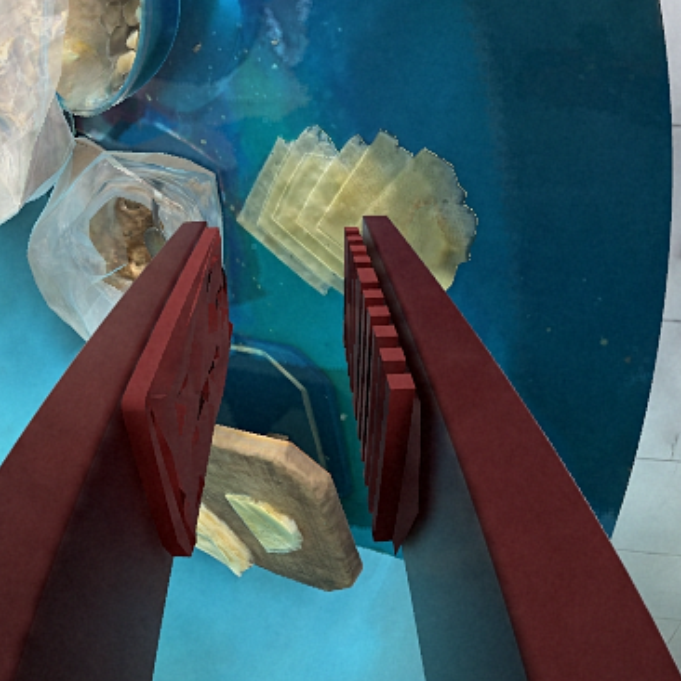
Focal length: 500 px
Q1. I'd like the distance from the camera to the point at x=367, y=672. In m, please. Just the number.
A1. 1.254

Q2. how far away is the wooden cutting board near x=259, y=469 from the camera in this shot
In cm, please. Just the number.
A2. 34.2

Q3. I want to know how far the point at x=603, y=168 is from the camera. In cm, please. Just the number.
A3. 18.7

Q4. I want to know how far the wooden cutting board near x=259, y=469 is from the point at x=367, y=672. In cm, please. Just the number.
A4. 129.0

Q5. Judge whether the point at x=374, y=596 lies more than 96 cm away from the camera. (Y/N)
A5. Y.

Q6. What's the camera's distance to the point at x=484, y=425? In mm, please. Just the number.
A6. 33

